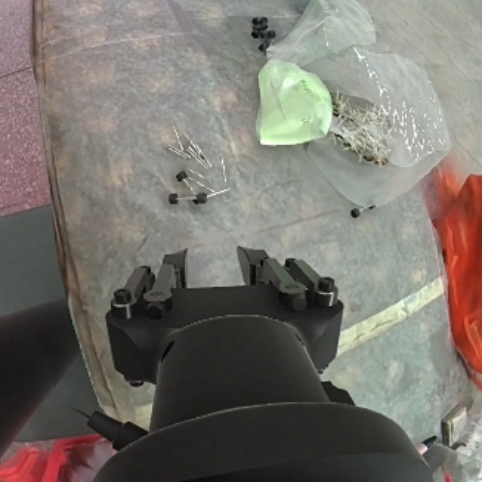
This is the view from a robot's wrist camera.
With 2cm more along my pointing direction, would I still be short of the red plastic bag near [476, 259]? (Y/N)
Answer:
Y
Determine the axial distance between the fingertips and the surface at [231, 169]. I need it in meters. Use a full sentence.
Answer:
Counting only the direction the gripper points, the surface at [231, 169] is ahead of the jaw tips by 0.061m.
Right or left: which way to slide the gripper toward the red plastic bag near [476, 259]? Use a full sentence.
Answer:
The red plastic bag near [476, 259] lies to the gripper's right.
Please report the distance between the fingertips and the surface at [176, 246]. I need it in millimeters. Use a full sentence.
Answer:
From the end effector fingertips to the surface at [176, 246] it is 41mm.
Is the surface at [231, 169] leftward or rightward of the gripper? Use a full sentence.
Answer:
The lateral correction needed for the surface at [231, 169] is to the right.
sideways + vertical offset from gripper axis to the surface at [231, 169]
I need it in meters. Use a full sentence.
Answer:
Aligning the claw with the surface at [231, 169] in the gripper's own frame takes 0.019m right and 0.055m up.
